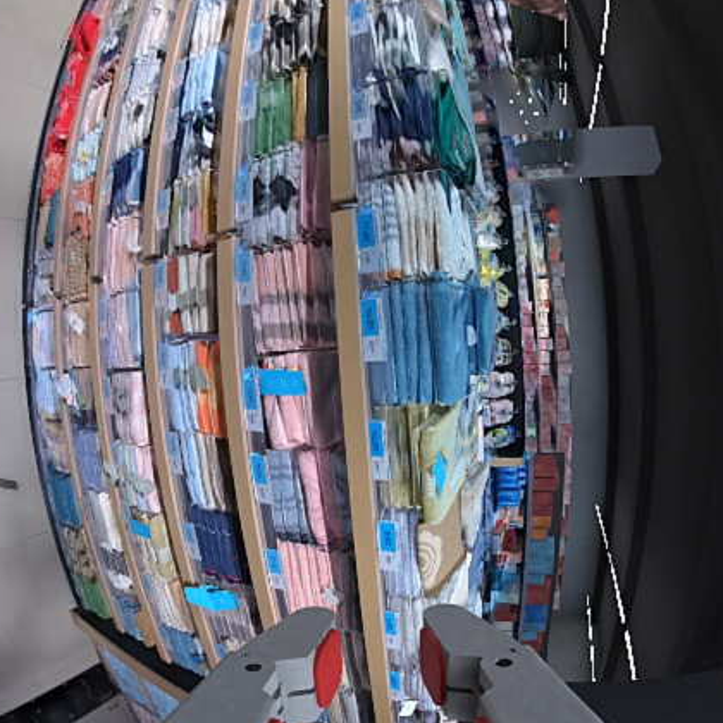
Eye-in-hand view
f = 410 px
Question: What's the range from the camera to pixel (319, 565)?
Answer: About 75 centimetres.

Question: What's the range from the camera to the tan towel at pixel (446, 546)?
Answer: About 67 centimetres.

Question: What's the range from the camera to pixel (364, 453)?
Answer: About 63 centimetres.

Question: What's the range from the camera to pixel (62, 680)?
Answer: About 106 centimetres.

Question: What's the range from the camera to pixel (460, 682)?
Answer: About 12 centimetres.

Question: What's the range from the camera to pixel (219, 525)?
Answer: About 84 centimetres.

